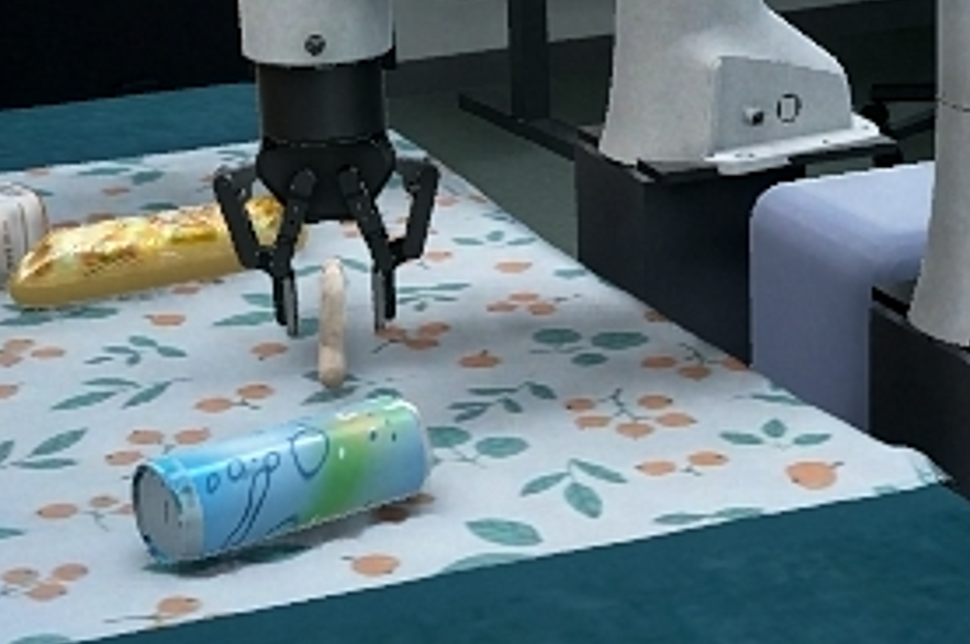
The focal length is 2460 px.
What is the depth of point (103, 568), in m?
1.207
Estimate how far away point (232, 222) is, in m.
1.462
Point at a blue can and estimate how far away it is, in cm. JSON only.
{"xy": [180, 505], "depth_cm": 118.1}
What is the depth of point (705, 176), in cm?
188.7
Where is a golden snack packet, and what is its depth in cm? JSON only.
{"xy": [134, 267], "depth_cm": 162.7}
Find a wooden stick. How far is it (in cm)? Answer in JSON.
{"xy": [334, 274], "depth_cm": 161.5}
